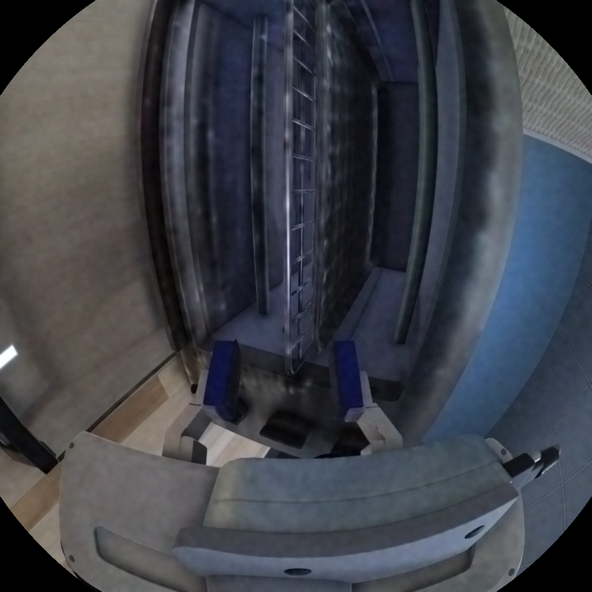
The front-to-back separation from pixel (x=459, y=445) back to pixel (x=292, y=362) is 0.122 m.
The z-distance from the camera to pixel (x=117, y=436) is 0.153 m.
Of the two, pixel (x=441, y=335) and pixel (x=401, y=330), the one nearest the camera is pixel (x=441, y=335).
Measured from the camera, pixel (x=162, y=66) is 0.093 m away.
Pixel (x=292, y=300) has a depth from the camera of 0.263 m.
Taking depth into account, pixel (x=292, y=300) and pixel (x=292, y=362) are 0.099 m apart.
